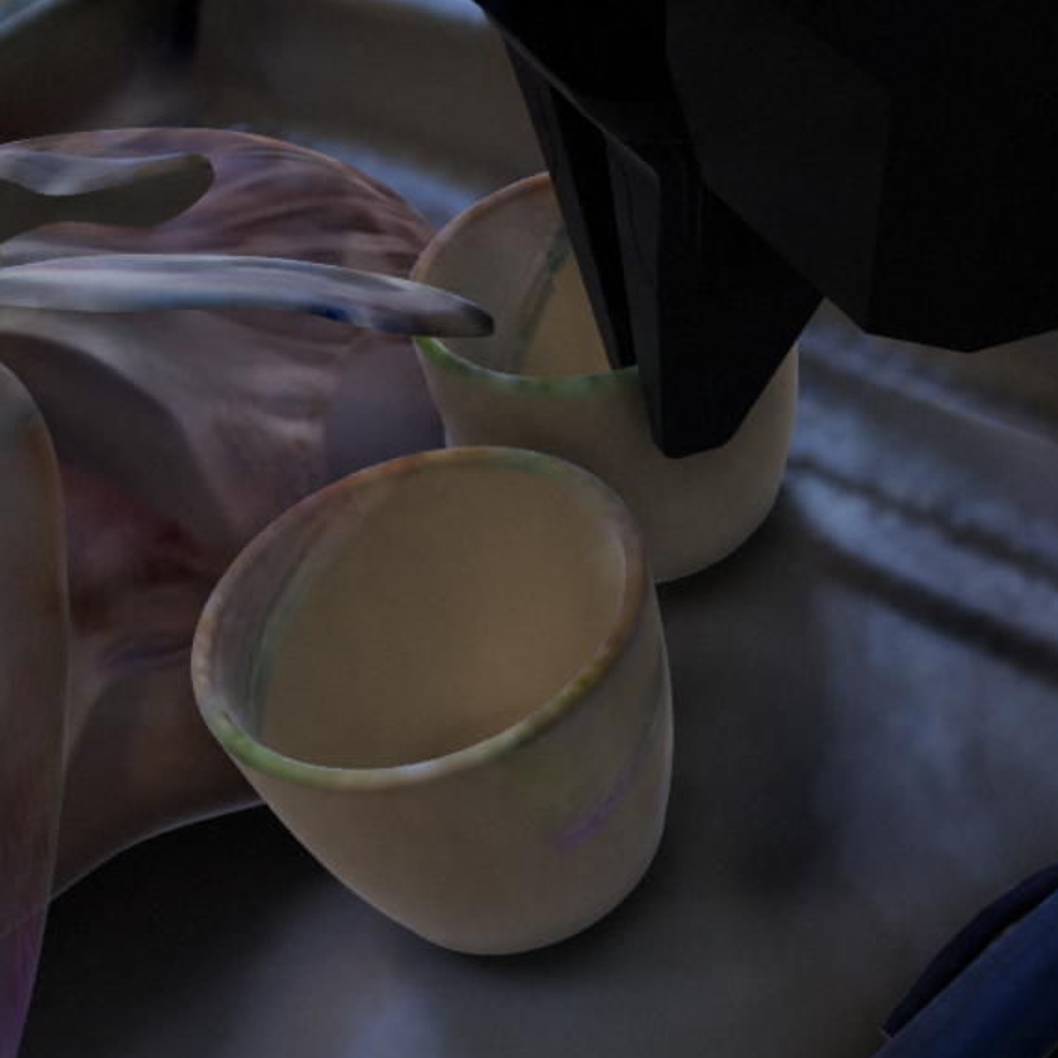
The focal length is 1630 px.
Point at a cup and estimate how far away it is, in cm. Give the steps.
Location: (440, 652)
Edges: (319, 491), (630, 892)
Apparent size = √((630 - 319)² + (892 - 491)²) = 507 px
Real size ≈ 6.7 cm
Depth = focal length · real size / apparent size = 1630 · 6.7 / 507 = 21.5 cm
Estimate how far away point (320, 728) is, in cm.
22.4
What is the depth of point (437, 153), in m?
0.357
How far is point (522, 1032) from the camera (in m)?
0.217
